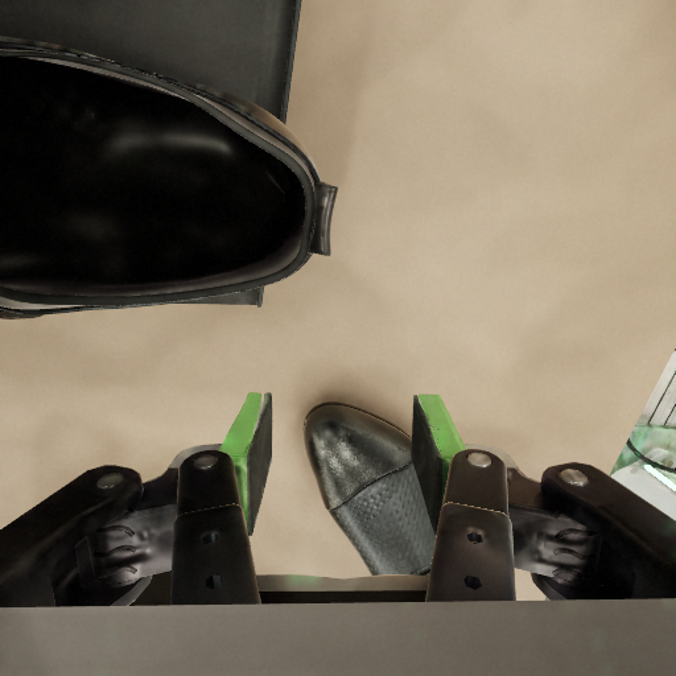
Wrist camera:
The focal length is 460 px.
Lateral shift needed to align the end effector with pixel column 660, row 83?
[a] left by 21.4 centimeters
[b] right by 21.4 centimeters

[b] right by 21.4 centimeters

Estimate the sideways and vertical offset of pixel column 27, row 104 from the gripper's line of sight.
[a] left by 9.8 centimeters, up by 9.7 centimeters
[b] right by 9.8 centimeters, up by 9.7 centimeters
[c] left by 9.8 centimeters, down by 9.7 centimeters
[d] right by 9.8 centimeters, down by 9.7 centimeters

[a] left by 9.8 centimeters, up by 9.7 centimeters

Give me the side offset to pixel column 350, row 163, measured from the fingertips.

Right by 0.7 centimeters

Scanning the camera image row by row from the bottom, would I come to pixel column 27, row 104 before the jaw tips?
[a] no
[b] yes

[a] no

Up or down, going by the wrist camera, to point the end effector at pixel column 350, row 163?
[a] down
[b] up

[b] up

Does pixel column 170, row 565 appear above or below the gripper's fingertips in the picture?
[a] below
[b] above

[a] below

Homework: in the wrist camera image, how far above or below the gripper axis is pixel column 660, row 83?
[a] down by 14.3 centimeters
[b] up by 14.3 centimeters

[b] up by 14.3 centimeters

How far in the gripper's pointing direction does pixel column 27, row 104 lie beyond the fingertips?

2.3 centimeters

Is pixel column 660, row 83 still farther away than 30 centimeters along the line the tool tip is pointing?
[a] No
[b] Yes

[a] No

